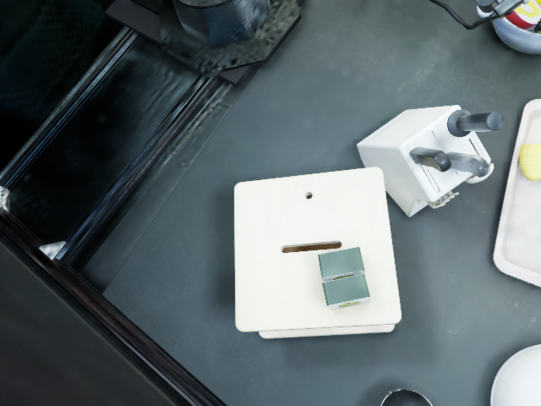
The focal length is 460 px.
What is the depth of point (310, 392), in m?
0.498
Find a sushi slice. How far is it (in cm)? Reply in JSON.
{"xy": [334, 294], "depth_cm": 37.9}
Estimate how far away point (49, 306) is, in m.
0.505
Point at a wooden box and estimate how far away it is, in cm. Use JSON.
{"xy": [265, 240], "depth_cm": 44.7}
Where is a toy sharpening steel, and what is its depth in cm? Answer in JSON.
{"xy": [460, 126], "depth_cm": 41.3}
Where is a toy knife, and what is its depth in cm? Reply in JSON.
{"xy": [472, 161], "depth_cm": 38.0}
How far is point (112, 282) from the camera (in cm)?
58.9
